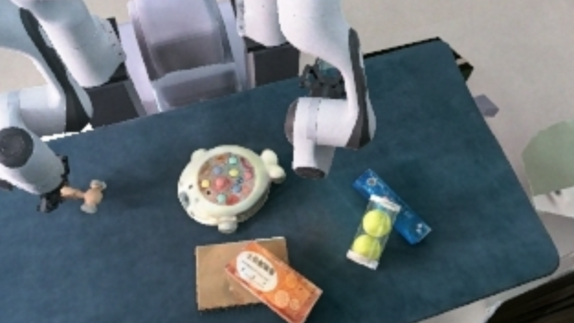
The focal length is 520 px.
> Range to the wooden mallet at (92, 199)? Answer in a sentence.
It's about 1.21 meters away.
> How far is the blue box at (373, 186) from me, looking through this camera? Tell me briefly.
Close to 1.25 meters.
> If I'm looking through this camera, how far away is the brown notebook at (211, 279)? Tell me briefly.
1.18 meters or so.
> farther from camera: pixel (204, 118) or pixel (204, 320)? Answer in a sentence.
Pixel (204, 118) is farther.
